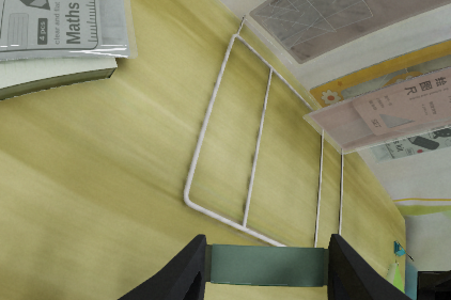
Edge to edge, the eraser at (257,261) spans 1.6cm.
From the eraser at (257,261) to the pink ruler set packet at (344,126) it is 20.4cm.
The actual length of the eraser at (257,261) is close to 4.9cm.
